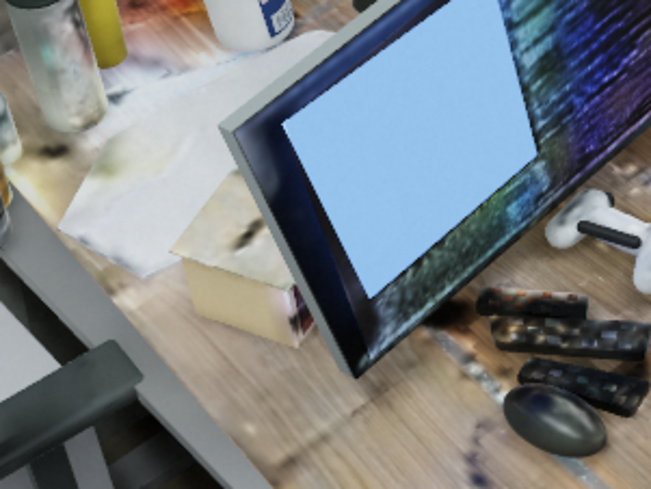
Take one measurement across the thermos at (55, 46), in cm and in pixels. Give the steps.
Physical span ≈ 8.2 cm
Opposite edges: (24, 58), (88, 35)
Span in the image = sqrt((88 - 24)^2 + (58 - 35)^2) = 68 px
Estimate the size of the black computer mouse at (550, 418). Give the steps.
Physical span ≈ 11.8 cm
Opposite edges: (505, 396), (604, 445)
Span in the image = sqrt((604 - 505)^2 + (445 - 396)^2) = 110 px
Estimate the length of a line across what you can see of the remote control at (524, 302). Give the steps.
Physical span ≈ 12.2 cm
Opposite edges: (478, 300), (588, 305)
Span in the image = sqrt((588 - 478)^2 + (305 - 300)^2) = 110 px
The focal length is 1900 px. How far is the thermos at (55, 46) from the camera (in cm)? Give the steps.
Distance from the camera = focal length * physical span / span in the image = 1900 * 8.2 / 68 = 229.1 cm
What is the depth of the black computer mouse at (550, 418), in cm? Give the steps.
Distance from the camera = focal length * physical span / span in the image = 1900 * 11.8 / 110 = 203.8 cm
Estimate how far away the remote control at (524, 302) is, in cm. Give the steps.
Distance from the camera = focal length * physical span / span in the image = 1900 * 12.2 / 110 = 210.7 cm
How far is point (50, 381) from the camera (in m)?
2.108
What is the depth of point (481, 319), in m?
2.121
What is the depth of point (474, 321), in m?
2.120
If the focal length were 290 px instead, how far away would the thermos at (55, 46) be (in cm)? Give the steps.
Distance from the camera = focal length * physical span / span in the image = 290 * 8.2 / 68 = 35.0 cm
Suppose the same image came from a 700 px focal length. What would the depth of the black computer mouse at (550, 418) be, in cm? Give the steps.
Distance from the camera = focal length * physical span / span in the image = 700 * 11.8 / 110 = 75.1 cm
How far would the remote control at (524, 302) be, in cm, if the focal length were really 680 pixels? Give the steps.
Distance from the camera = focal length * physical span / span in the image = 680 * 12.2 / 110 = 75.4 cm
